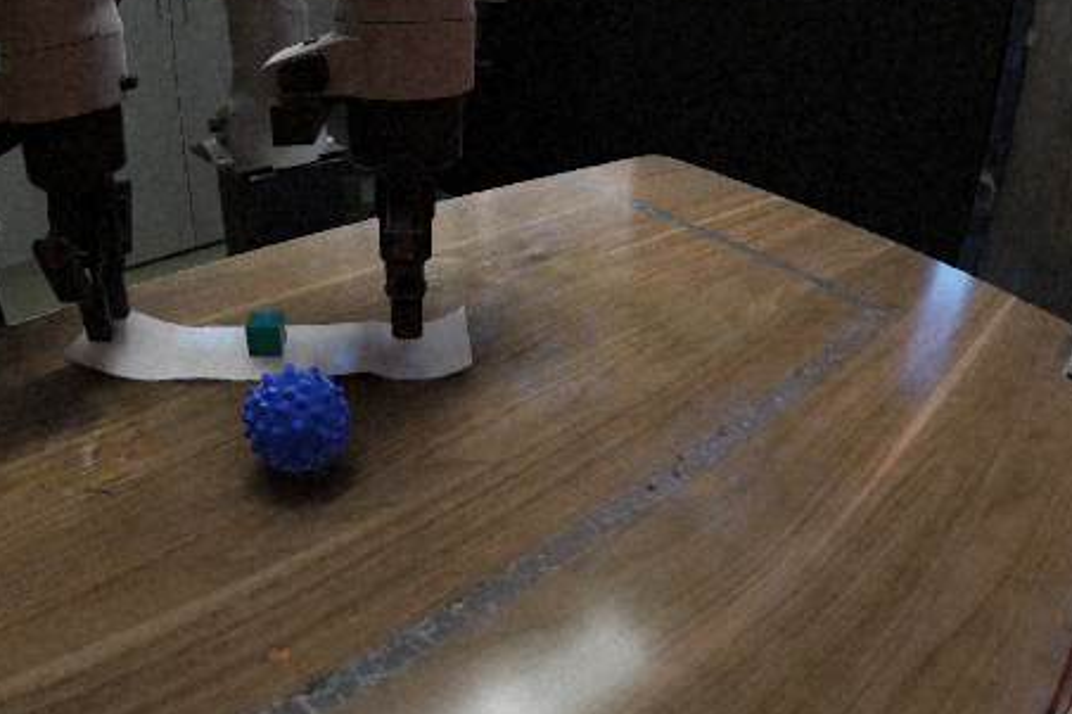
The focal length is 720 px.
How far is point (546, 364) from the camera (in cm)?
52.9
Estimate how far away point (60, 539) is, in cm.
36.3
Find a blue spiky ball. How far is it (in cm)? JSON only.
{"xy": [290, 402], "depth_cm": 38.8}
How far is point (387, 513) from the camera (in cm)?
39.5
